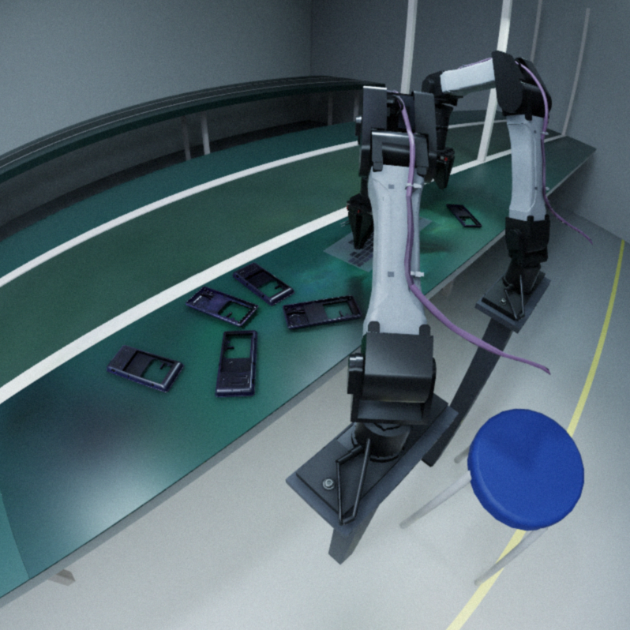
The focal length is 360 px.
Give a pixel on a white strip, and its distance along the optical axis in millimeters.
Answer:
(36, 374), 492 millimeters

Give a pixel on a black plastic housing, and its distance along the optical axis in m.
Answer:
[252,281], 0.669 m

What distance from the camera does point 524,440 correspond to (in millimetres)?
731

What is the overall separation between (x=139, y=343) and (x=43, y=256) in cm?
52.6

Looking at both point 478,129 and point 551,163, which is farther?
point 478,129

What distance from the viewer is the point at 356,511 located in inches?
13.29

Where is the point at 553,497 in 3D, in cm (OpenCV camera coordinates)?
(53.4, 40.7, 61.4)

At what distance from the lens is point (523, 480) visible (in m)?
0.657

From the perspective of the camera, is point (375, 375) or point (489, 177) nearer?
point (375, 375)

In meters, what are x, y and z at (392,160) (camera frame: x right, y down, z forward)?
(0.090, -0.181, 0.392)

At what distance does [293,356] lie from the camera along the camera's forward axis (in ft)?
1.774

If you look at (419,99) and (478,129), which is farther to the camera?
(478,129)

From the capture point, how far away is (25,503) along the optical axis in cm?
33.0

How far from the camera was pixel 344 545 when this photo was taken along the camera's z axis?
2.366ft

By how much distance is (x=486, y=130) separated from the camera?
4.091ft

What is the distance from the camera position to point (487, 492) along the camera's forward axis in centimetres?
64.8

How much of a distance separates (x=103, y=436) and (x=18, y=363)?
283 mm

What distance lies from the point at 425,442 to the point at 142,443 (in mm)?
367

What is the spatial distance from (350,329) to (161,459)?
0.347 meters
